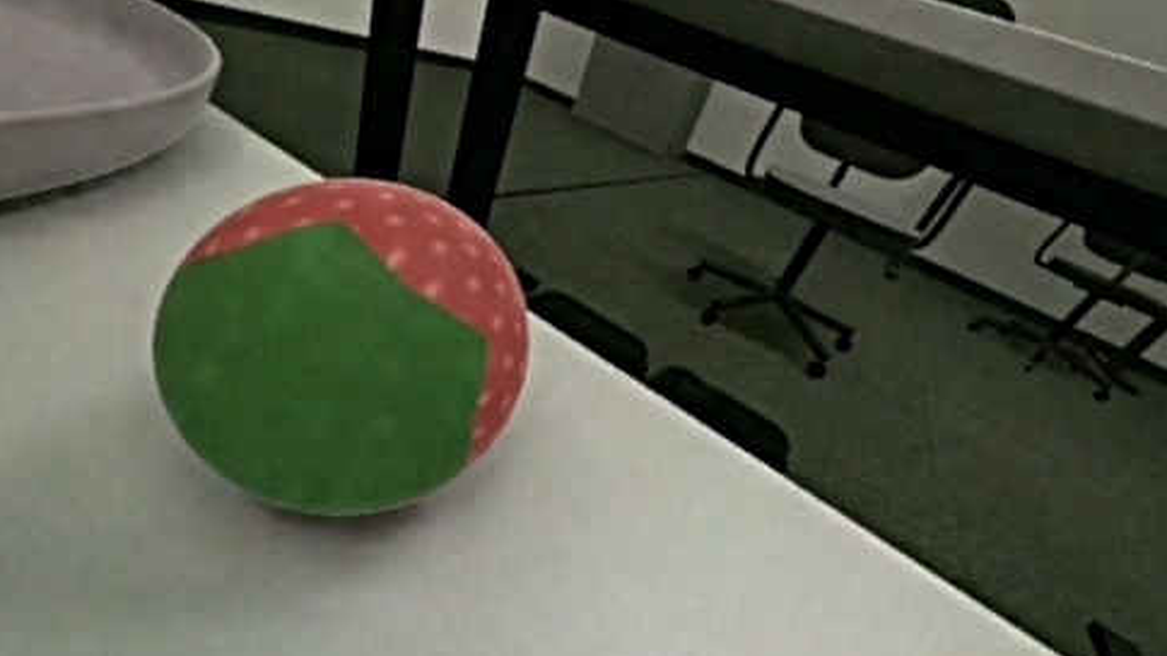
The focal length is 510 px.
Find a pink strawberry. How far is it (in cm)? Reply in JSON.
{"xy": [403, 382], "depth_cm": 5.5}
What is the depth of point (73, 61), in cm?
18.0
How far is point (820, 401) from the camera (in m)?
1.470
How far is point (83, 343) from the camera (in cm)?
8.7
